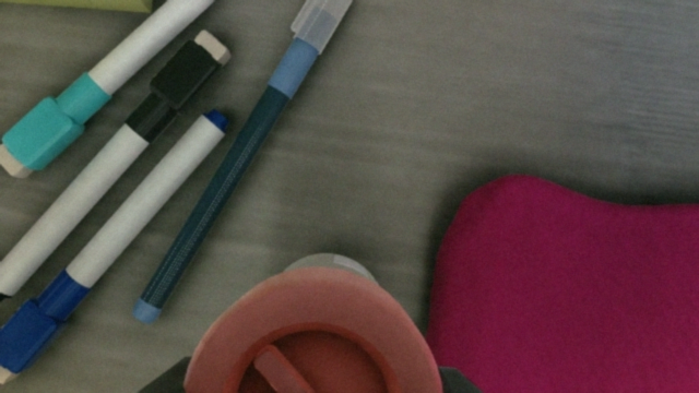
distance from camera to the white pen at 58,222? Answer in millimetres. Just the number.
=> 227
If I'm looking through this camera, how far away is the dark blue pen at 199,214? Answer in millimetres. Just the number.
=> 228
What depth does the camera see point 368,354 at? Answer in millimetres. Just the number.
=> 119
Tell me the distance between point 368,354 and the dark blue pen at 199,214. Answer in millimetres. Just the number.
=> 123
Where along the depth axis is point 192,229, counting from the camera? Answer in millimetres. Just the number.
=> 228
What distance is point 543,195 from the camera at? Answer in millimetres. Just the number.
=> 214
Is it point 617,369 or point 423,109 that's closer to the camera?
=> point 617,369
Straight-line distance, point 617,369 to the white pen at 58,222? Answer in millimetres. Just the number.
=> 178
